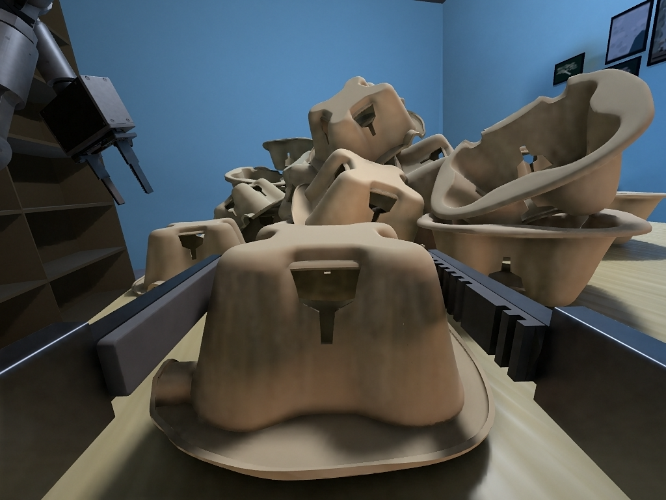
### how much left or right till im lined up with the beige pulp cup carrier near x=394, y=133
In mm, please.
right 62mm

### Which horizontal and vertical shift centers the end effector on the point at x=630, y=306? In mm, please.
right 162mm, down 32mm

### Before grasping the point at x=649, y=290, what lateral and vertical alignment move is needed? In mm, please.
right 193mm, down 30mm

